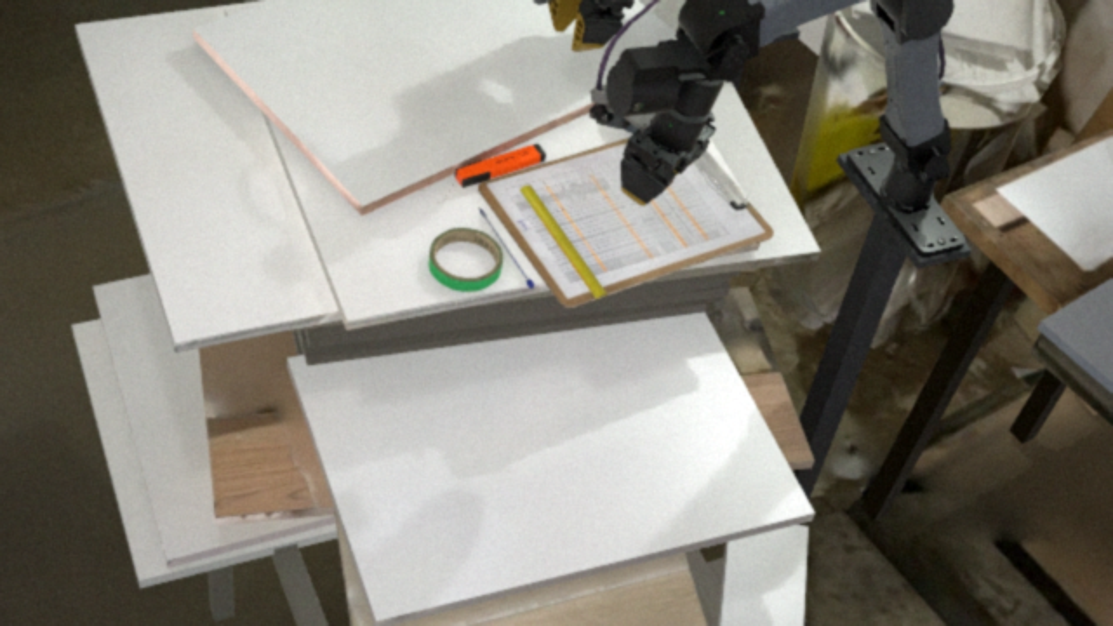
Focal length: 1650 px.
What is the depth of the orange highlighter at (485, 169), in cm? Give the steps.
Physical span ≈ 8.8 cm
Edge pixels: (457, 179), (519, 158)
Apparent span = √((519 - 457)² + (179 - 158)²) = 65 px
Depth = focal length · physical span / apparent span = 1650 · 8.8 / 65 = 223.4 cm
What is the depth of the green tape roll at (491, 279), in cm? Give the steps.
Physical span ≈ 8.8 cm
Edge pixels: (429, 259), (502, 259)
Apparent span = 502 - 429 = 73 px
Depth = focal length · physical span / apparent span = 1650 · 8.8 / 73 = 198.9 cm
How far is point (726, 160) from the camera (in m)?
2.281
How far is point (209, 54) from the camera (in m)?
2.187
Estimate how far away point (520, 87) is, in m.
2.209
